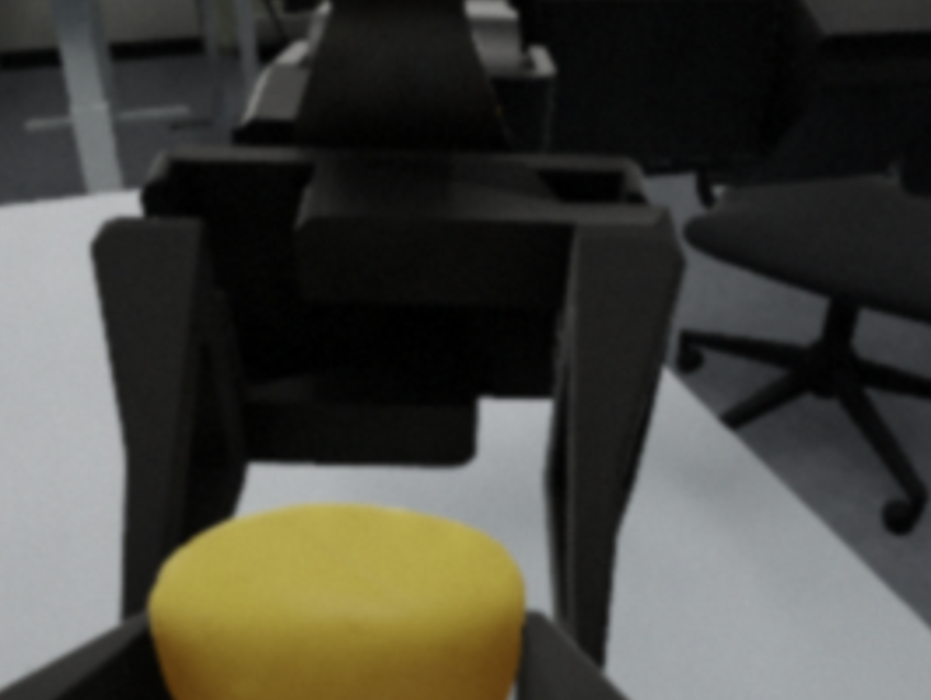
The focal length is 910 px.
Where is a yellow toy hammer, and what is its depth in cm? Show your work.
Position in the image: (278, 628)
Edges: (171, 691), (511, 691)
Size in pixels = 511 - 171 = 340 px
Actual size ≈ 3.6 cm
Depth = focal length × actual size / size in pixels = 910 × 3.6 / 340 = 9.6 cm
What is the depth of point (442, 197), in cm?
17.6
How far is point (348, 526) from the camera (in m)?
0.103
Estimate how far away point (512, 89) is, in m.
0.227
